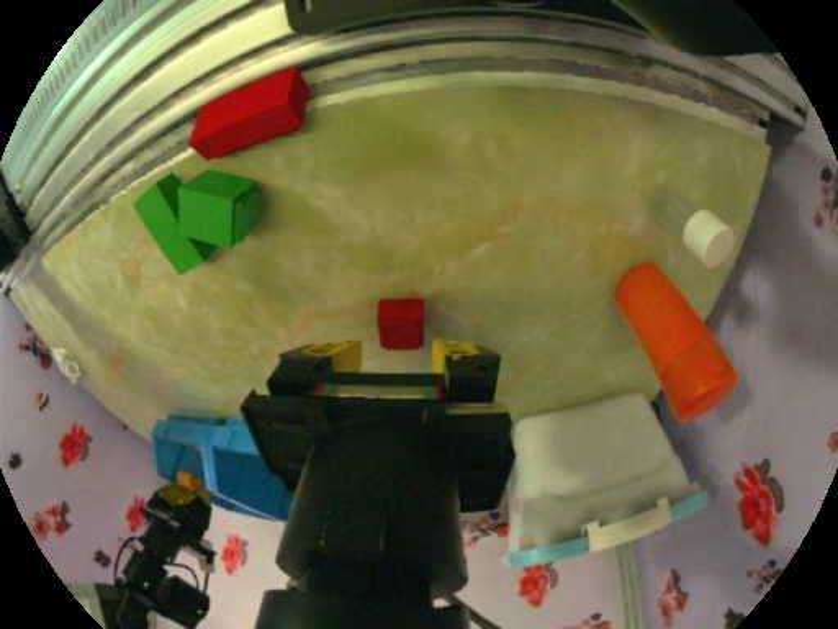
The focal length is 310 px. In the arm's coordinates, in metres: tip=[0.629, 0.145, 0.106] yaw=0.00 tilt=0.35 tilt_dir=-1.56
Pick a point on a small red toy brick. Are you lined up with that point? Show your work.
Small red toy brick: at (409, 312)
Where the gripper would land: (397, 330)
Gap right in the image ≈ 0.008 m
Gap up in the image ≈ 0.007 m
Image right, in the arm's axes = (cos(yaw), sin(yaw)) = (cos(0.00), sin(0.00)) = (1.000, 0.000)
Image up, in the arm's axes = (-sin(yaw), cos(yaw)) = (0.000, 1.000)
Move = gap right × image right + gap up × image up = 0.008 × (1.000, 0.000) + 0.007 × (0.000, 1.000) = (0.008, 0.007) m
New position = tip + move = (0.629, 0.145) + (0.008, 0.007) = (0.637, 0.152) m
Distance to move = √(0.008² + 0.007²) = 0.011 m
Lined up (within 0.02 m)? 0.011 < 0.02, so yes
